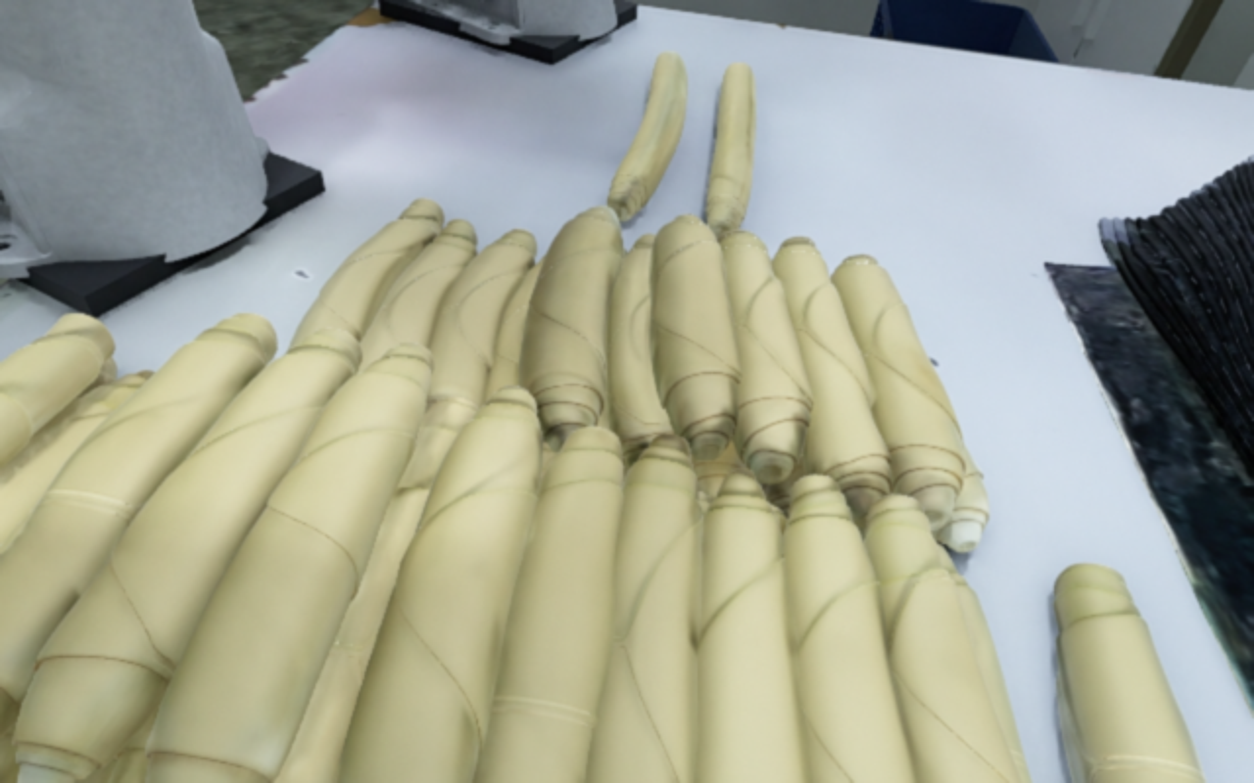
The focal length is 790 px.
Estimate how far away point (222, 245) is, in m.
0.477
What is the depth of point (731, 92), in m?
0.653
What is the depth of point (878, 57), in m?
0.823
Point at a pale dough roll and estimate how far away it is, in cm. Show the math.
Location: (872, 306)
Endpoints: (870, 399), (940, 379)
Size in the image = √((940 − 870)² + (399 − 379)²) = 73 px
Actual size ≈ 3.5 cm
Distance = focal length × actual size / size in the image = 790 × 3.5 / 73 = 37.9 cm
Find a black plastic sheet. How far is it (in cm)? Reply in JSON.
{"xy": [1170, 443], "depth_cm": 41.8}
